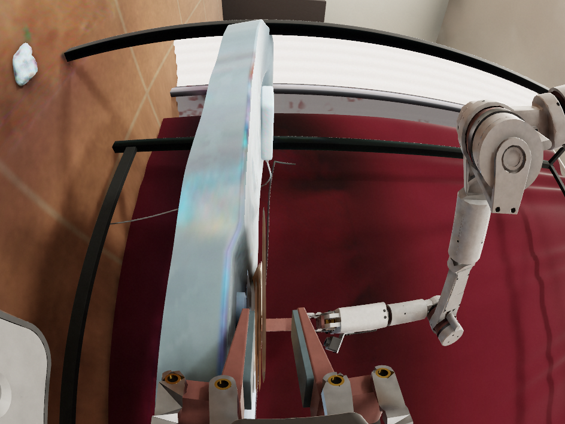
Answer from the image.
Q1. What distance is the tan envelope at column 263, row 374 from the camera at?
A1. About 12.9 centimeters.

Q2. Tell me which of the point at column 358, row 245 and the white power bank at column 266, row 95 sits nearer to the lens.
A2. The white power bank at column 266, row 95 is closest.

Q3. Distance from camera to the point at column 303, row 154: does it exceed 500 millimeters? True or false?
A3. True

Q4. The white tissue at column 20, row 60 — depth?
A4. It's roughly 24.1 centimeters from the lens.

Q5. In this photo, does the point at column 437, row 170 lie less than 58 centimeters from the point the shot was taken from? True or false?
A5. False

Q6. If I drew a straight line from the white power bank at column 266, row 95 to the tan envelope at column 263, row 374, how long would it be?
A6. I get 45.2 centimeters.

